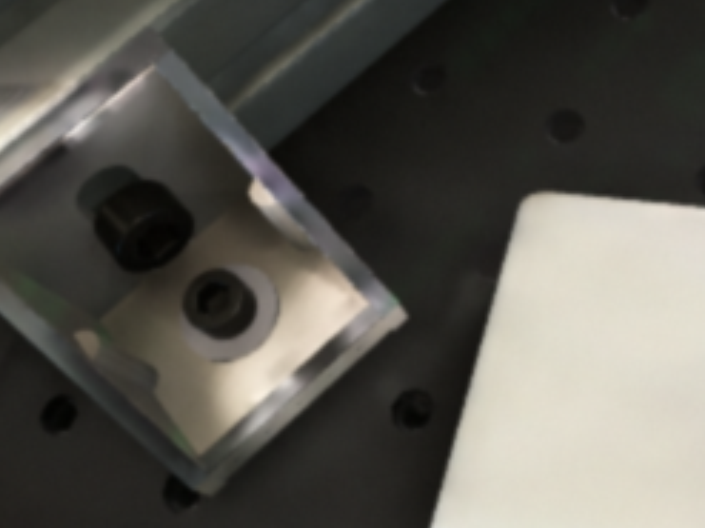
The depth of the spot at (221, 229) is 15.3 centimetres.
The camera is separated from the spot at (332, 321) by 14.1 centimetres.
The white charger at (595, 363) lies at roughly 11.1 centimetres from the camera.
